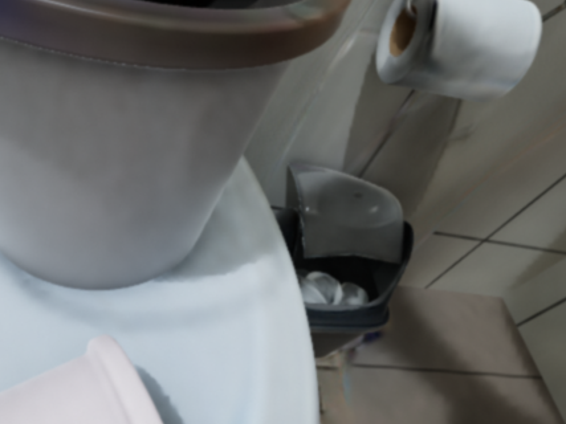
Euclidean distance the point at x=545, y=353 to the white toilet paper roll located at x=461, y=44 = 76.9 cm.
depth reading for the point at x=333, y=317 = 57.3 cm.
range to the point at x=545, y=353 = 88.6 cm.
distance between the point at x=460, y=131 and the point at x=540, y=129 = 10.8 cm.
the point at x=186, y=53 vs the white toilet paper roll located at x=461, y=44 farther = The white toilet paper roll located at x=461, y=44.
